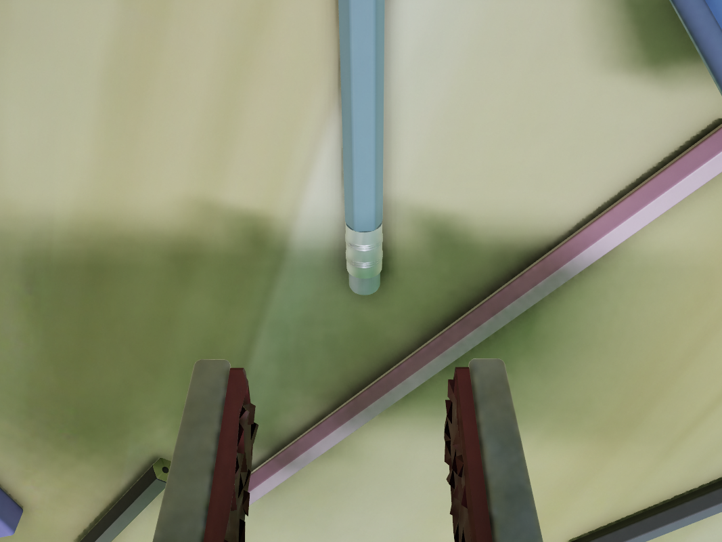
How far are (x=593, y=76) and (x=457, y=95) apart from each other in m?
0.026

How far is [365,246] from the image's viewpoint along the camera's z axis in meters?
0.155

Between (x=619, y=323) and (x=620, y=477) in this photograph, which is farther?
(x=620, y=477)

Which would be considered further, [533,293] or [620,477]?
[620,477]

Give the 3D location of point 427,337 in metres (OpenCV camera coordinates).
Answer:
(0.016, 0.016, 0.182)

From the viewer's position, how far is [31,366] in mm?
189

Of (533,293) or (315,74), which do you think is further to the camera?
(533,293)

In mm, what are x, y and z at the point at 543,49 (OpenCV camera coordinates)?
(33, -41, 136)

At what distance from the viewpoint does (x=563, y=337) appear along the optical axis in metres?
0.182

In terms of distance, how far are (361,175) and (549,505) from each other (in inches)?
5.31

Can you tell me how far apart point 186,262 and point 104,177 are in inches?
1.03

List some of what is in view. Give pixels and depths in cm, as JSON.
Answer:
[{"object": "blue-grey pencil", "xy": [358, 58], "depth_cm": 13.0}, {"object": "black pencil", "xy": [109, 530], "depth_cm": 22.3}, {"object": "dark grey pencil", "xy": [714, 494], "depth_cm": 21.6}, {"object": "pink pencil", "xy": [375, 402], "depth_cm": 18.7}]

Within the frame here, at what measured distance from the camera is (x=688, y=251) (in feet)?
0.543

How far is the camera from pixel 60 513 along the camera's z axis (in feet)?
0.755

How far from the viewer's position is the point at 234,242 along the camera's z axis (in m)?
0.164

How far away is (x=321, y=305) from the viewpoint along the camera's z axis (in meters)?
0.176

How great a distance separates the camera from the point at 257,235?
0.163m

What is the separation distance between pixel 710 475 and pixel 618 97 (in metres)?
0.131
